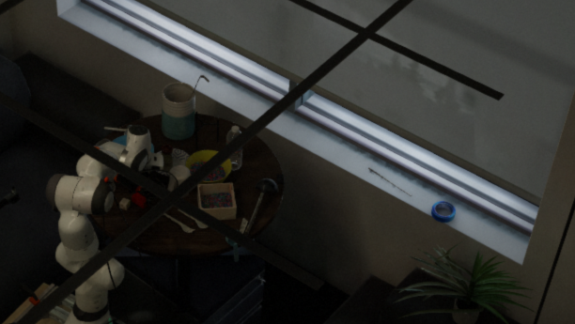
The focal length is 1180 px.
the potted plant at (463, 301) distance from lens: 4.61 metres
the blue tape roll at (436, 216) depth: 4.67 metres
the ladle at (264, 186) range from camera: 4.39 metres
distance camera to pixel (220, 110): 5.15 metres
